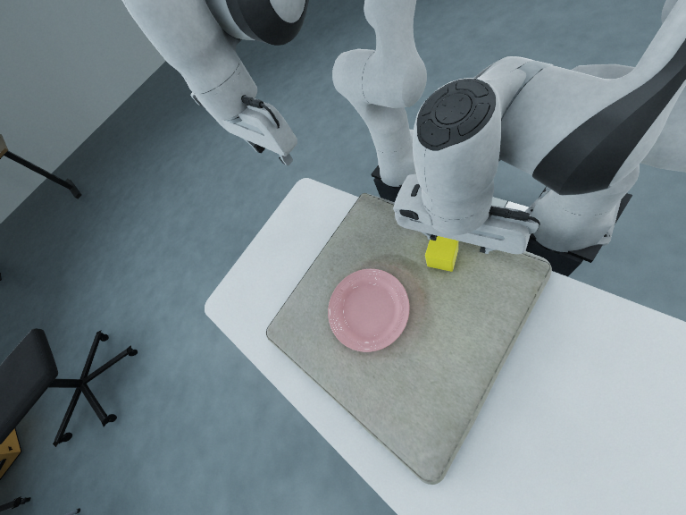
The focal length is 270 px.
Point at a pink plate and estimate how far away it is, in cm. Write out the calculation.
Location: (376, 312)
Edges: (368, 269), (368, 352)
Size in pixels = 352 - 269 = 83 px
Physical size ≈ 19.8 cm
Depth = focal length × physical size / size in pixels = 270 × 19.8 / 83 = 64.4 cm
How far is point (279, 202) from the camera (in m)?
2.08
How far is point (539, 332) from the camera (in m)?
0.57
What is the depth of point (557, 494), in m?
0.47
